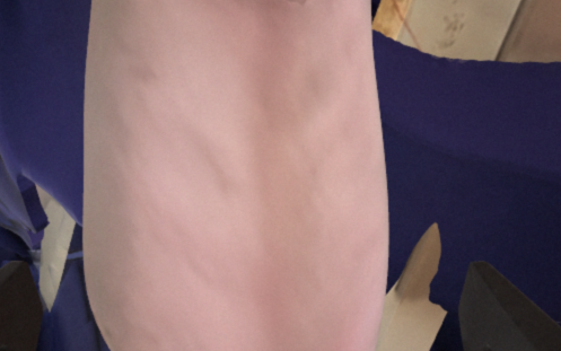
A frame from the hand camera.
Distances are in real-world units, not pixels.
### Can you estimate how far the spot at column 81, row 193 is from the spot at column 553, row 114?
Approx. 17.5 centimetres

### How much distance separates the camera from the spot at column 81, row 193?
Approx. 24.8 centimetres

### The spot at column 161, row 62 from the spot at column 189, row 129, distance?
Approx. 1.4 centimetres

